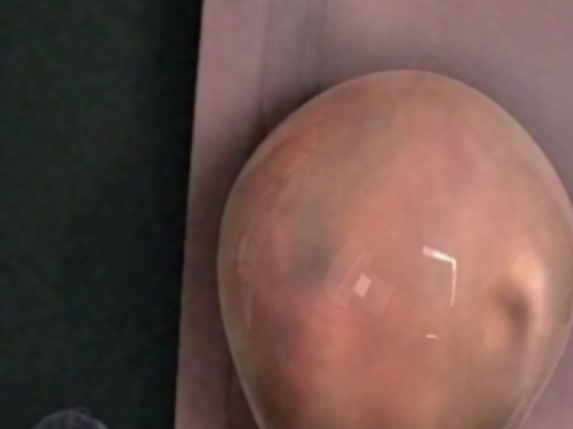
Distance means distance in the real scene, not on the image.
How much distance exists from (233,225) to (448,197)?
2.5 centimetres

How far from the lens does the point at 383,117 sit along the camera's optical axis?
5.63 inches

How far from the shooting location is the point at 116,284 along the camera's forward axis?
189mm

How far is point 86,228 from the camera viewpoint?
7.28 inches

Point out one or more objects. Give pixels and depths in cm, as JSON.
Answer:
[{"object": "round food", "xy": [361, 217], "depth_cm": 13.9}]

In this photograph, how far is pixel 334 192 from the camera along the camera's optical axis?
0.463 feet

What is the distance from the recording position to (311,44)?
0.557 feet

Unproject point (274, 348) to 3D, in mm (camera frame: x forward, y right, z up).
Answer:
(147, -1, -14)

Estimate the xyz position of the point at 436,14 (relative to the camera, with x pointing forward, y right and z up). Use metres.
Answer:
(0.168, 0.018, 0.024)

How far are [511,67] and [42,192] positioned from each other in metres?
0.06

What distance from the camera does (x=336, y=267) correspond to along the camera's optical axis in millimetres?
140

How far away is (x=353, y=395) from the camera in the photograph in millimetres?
144

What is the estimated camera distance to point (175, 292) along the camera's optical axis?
0.620ft

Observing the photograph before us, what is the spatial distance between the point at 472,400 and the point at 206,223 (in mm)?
42
